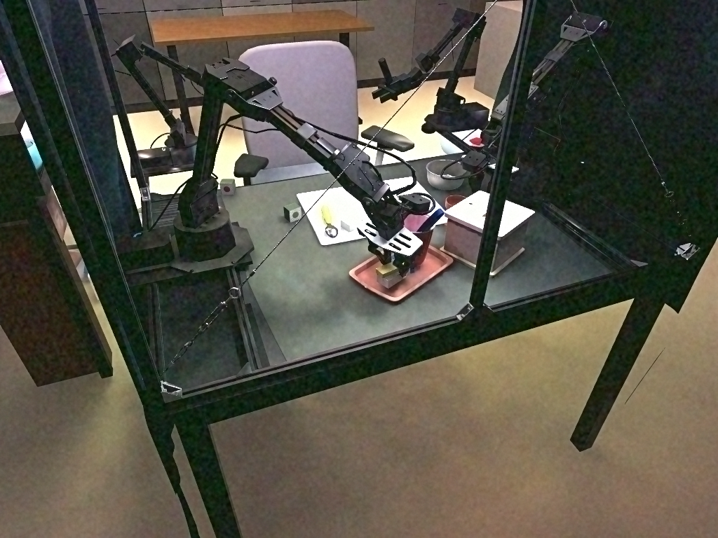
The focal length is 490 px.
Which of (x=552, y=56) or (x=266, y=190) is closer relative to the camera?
(x=552, y=56)

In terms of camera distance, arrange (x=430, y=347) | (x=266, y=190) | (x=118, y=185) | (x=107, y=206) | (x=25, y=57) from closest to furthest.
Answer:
(x=25, y=57)
(x=430, y=347)
(x=107, y=206)
(x=118, y=185)
(x=266, y=190)

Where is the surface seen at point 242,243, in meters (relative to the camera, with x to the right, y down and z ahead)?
(-0.277, -0.061, 1.151)

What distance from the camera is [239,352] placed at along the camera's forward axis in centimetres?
91.0

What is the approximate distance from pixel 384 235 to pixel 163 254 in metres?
0.495

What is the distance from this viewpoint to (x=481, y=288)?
927 mm

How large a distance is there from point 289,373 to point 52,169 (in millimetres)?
488

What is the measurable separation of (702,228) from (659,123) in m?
0.271

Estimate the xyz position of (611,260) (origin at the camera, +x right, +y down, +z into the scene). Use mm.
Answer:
(600, -19, 1153)

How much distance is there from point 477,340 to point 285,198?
26.60 inches

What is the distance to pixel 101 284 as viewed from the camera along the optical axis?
2.143 feet

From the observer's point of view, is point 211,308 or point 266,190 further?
point 266,190

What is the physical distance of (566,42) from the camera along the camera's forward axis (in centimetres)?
118.1

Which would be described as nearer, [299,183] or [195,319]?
[195,319]

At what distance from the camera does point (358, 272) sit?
109.8 centimetres

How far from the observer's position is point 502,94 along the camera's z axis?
179.7 centimetres

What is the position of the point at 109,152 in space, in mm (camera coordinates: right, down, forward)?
(-560, -262, 1092)

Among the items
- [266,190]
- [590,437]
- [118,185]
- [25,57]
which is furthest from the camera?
[590,437]

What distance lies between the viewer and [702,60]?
1038 mm

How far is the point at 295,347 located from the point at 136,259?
0.421 m

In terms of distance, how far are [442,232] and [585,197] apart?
1.583ft

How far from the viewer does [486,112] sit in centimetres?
179.8

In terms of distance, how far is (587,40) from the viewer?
3.789 ft
